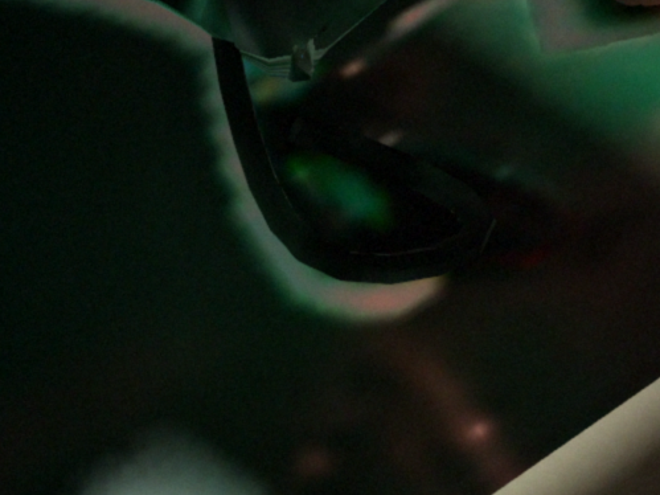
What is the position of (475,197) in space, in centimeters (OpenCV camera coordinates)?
(2.5, -0.9, 36.1)

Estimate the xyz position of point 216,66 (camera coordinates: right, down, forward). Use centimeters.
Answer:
(-2.0, -3.2, 37.7)

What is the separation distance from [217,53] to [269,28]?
0.055 feet

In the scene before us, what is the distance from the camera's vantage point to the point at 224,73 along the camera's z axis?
376mm

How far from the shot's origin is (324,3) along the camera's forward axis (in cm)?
36.7

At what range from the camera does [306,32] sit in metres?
0.367

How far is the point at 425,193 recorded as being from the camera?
0.365 metres

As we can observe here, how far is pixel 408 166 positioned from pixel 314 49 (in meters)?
0.027

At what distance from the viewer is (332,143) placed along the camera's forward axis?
368 millimetres

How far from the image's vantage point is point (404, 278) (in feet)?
1.183

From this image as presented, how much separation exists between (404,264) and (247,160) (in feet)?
0.112

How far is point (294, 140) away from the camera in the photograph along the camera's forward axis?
371 mm

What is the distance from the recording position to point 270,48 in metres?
0.368

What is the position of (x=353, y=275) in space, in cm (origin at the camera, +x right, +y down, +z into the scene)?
(0.4, 0.5, 36.2)

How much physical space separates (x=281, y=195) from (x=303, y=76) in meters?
0.023

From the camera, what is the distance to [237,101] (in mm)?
373

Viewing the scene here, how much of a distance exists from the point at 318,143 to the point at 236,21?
0.026 meters
